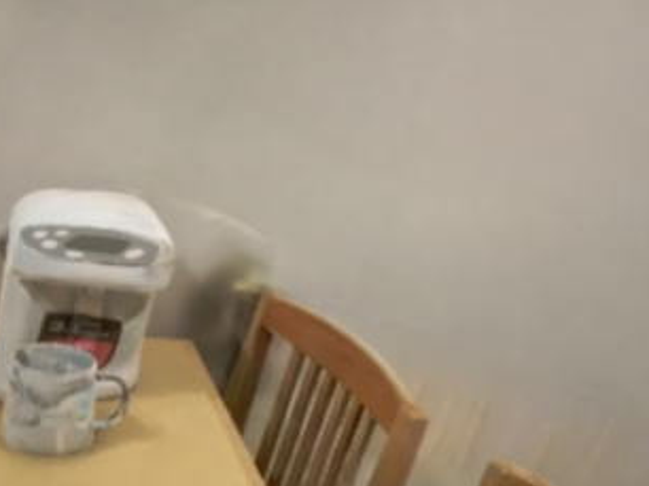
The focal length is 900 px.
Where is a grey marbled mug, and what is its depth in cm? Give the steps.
Position in the image: (43, 417)
Edges: (6, 395), (126, 410)
Apparent span = √((126 - 6)² + (410 - 395)²) = 121 px
Physical span ≈ 13.5 cm
Distance from the camera = focal length × physical span / apparent span = 900 × 13.5 / 121 = 100.4 cm
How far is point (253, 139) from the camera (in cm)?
137.0
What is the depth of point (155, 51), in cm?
127.6
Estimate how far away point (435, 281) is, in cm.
157.4
